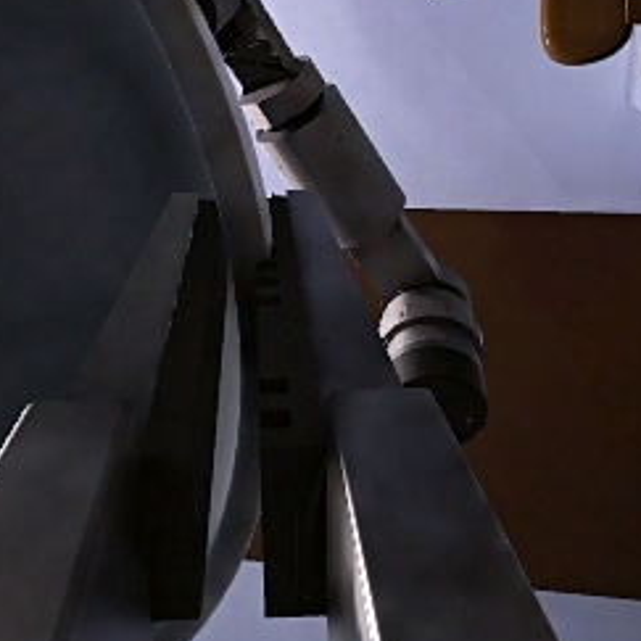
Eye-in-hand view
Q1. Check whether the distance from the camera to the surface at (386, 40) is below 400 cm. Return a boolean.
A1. true

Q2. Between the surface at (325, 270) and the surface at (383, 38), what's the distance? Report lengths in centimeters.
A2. 198.3

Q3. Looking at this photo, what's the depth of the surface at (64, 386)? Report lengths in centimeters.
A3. 15.2

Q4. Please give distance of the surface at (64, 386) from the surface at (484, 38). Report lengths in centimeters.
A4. 193.4

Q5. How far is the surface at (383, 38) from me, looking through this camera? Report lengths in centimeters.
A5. 191.2

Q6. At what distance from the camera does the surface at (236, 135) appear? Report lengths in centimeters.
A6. 7.0

